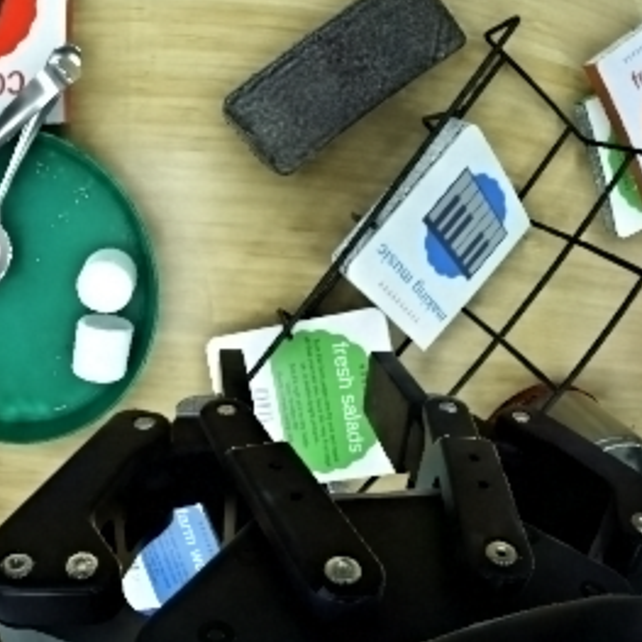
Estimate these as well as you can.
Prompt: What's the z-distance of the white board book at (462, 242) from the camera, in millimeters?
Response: In camera coordinates, the white board book at (462, 242) has a depth of 287 mm.

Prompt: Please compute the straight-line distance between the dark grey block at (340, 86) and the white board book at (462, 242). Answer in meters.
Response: In the real scene, the dark grey block at (340, 86) and the white board book at (462, 242) are separated by 0.101 m, point to point.

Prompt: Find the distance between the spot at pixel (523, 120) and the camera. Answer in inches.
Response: Looking through the camera, the spot at pixel (523, 120) is about 11.9 in away.

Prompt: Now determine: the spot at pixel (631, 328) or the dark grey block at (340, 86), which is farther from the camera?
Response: Measured from the camera, the farther of the spot at pixel (631, 328) and the dark grey block at (340, 86) is the spot at pixel (631, 328).

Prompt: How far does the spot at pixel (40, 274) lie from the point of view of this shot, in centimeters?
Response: The depth of the spot at pixel (40, 274) is 27.5 cm.

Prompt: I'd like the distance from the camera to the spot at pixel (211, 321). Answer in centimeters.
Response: The spot at pixel (211, 321) lies at roughly 30.7 cm from the camera.

